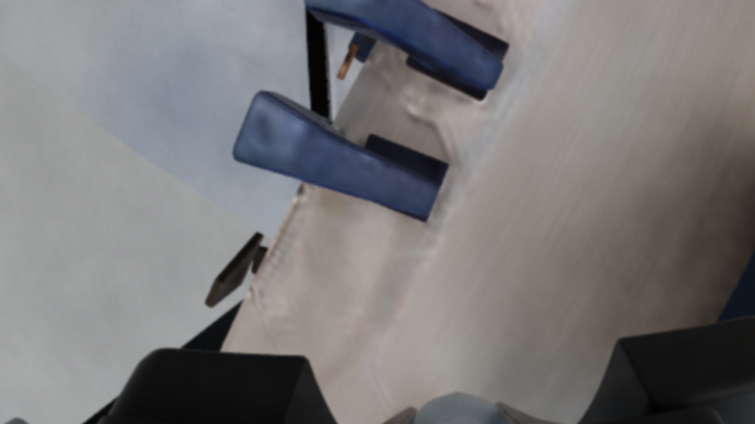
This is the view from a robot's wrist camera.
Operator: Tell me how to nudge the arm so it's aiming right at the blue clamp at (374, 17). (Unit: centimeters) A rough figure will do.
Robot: Needs 2cm left and 11cm up to point at the blue clamp at (374, 17).
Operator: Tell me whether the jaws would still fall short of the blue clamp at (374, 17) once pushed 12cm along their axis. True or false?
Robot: false
